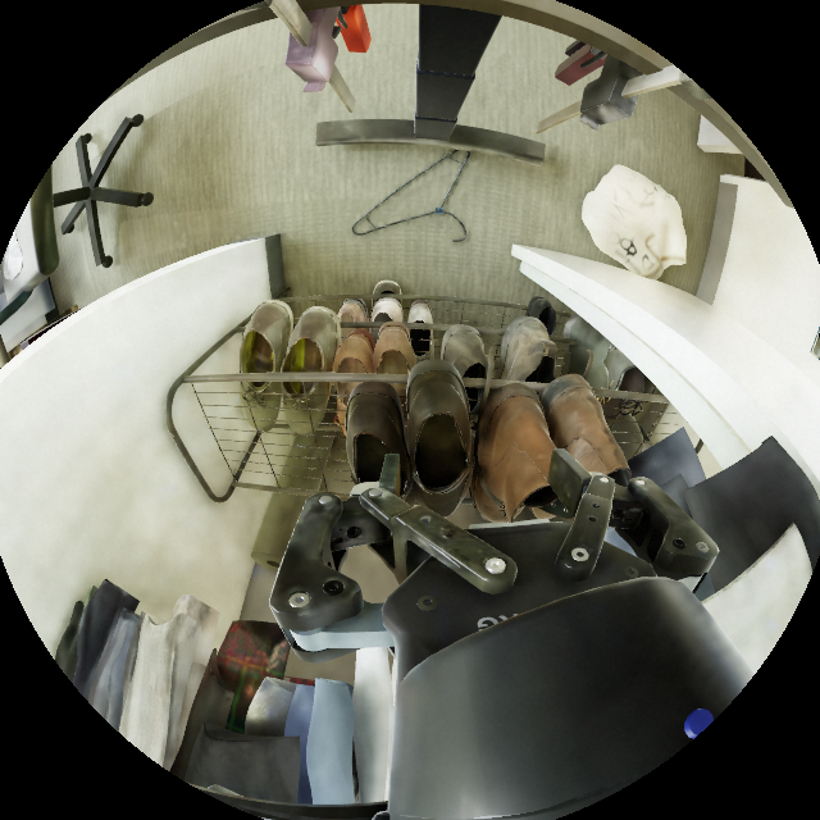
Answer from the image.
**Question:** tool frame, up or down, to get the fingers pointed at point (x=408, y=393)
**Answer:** Down

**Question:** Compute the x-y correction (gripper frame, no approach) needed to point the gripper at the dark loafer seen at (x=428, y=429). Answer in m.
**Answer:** Left: 0.018 metres; down: 0.069 metres

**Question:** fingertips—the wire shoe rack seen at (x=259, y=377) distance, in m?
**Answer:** 0.360 metres

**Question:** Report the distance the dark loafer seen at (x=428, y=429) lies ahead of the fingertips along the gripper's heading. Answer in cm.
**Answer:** 24.2 centimetres

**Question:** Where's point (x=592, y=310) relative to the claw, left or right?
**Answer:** Right

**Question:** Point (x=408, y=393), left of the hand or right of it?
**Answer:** Left

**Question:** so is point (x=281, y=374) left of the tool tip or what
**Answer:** Yes

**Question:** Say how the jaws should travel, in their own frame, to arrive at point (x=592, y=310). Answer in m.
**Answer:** Right: 0.269 metres; up: 0.120 metres; forward: 0.316 metres

